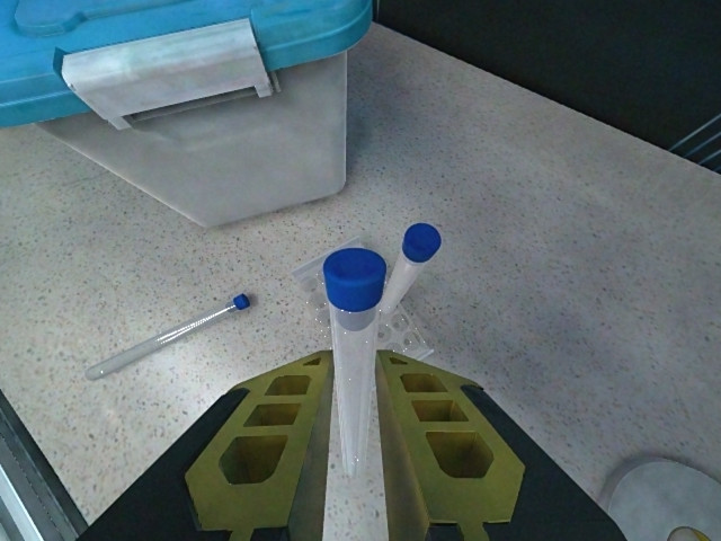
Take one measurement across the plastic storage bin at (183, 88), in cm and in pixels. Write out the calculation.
Actual span ≈ 19.0 cm
Edge pixels: (80, 153), (345, 99)
Span in pixels = √((345 - 80)² + (153 - 99)²) = 270 px
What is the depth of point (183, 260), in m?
0.280
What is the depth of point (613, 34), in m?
0.283
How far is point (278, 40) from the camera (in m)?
0.128
